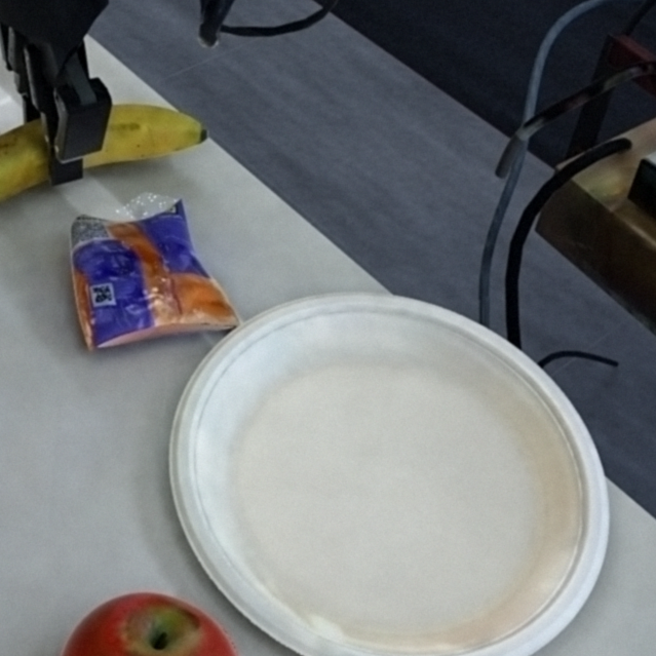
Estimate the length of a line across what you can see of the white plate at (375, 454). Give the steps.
Actual size ≈ 22.5 cm
Opposite edges: (170, 479), (605, 479)
Apparent size = 605 - 170 = 435 px
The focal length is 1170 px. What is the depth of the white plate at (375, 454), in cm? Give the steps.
Depth = focal length × actual size / apparent size = 1170 × 22.5 / 435 = 60.5 cm
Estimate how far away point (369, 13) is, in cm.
249.4
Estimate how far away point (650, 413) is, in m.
1.754
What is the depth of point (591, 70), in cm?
240.0
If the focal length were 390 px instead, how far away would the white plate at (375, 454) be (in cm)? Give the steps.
Depth = focal length × actual size / apparent size = 390 × 22.5 / 435 = 20.2 cm
